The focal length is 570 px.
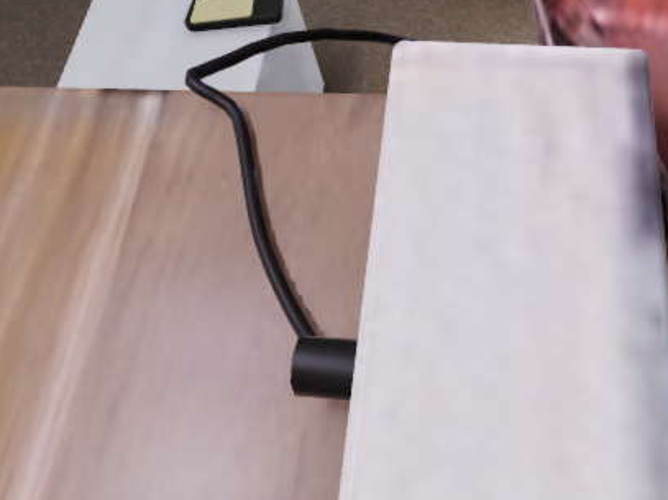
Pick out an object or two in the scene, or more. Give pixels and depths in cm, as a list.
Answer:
- white power strip box [529,381]: 11.9 cm

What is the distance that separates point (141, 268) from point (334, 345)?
0.082 metres

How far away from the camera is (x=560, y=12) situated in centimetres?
21.4

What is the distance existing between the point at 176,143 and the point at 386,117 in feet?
0.323

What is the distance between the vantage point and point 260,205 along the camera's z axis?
200 mm

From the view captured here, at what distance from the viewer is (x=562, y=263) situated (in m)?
0.127

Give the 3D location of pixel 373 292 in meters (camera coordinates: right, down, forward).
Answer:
(0.011, 0.010, 0.133)

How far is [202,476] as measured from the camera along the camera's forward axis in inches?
6.80

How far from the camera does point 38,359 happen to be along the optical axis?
0.198 m

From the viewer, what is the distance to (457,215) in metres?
0.137

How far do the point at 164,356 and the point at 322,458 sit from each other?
60 millimetres

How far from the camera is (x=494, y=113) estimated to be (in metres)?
0.146

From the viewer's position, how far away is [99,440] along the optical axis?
0.184 m

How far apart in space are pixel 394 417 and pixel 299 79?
1.091 metres

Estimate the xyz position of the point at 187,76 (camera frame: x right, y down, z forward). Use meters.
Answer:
(-0.049, -0.063, 0.219)

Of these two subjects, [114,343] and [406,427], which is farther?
[114,343]
